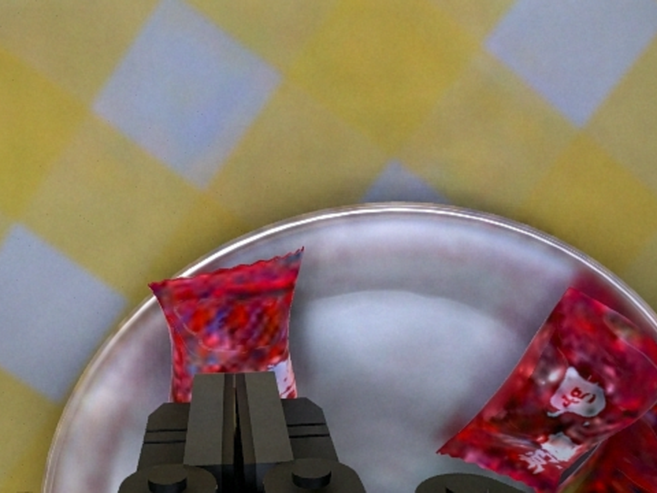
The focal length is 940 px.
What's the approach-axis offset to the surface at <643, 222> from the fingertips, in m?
Close to 0.042 metres.
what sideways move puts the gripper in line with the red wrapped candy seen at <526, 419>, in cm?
Around 5.8 centimetres to the right.
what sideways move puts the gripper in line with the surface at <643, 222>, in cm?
Maybe 8.5 centimetres to the right.
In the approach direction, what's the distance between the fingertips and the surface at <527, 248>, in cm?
The surface at <527, 248> is 2.8 centimetres ahead.
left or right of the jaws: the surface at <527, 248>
Right.
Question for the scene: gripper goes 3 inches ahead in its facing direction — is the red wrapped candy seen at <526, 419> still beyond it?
No.
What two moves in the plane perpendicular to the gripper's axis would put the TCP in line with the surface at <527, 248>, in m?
It's 0.056 metres to the right and 0.026 metres up.
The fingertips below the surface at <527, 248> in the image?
Yes.
